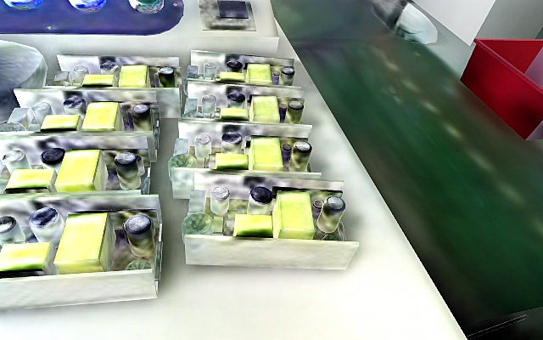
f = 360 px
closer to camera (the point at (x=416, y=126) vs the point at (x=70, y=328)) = The point at (x=70, y=328)
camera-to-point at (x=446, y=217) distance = 1310 mm
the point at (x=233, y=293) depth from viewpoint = 207 mm
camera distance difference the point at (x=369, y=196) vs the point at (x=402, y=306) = 60 mm
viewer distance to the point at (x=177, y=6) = 338 mm
